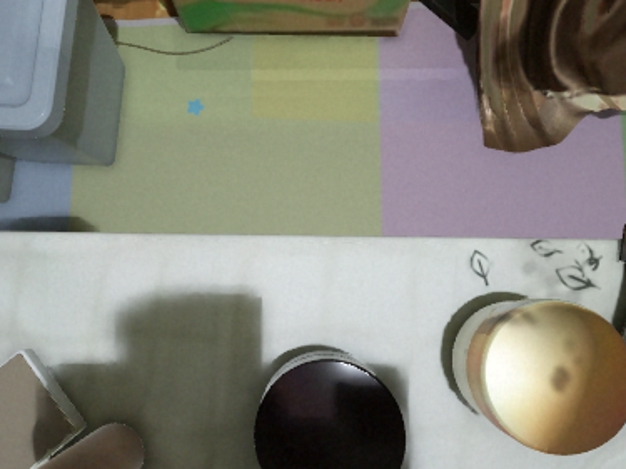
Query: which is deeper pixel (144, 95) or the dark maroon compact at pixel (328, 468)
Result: Pixel (144, 95)
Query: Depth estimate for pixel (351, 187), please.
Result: 658 millimetres
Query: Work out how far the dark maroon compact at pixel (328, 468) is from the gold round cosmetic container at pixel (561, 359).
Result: 118 millimetres
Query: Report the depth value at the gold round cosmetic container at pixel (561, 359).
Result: 186 millimetres
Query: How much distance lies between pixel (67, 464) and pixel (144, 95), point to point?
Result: 644 millimetres
